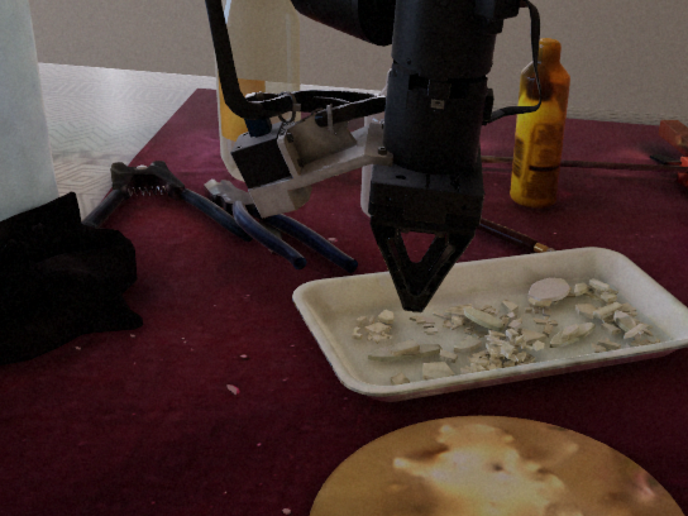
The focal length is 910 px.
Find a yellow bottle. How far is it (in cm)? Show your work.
Position in the image: (541, 148)
Edges: (530, 207), (547, 64)
Span in the image = sqrt((547 - 530)^2 + (207 - 64)^2) = 144 px
Physical span: about 13.0 cm
Distance = focal length * physical span / span in the image = 910 * 13.0 / 144 = 82.2 cm
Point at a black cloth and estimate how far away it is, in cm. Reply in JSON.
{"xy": [53, 256], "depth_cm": 63.1}
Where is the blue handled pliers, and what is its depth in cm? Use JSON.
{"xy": [300, 232], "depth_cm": 74.5}
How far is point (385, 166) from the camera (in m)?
0.525
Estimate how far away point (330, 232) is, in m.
0.781
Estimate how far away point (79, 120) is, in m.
0.952
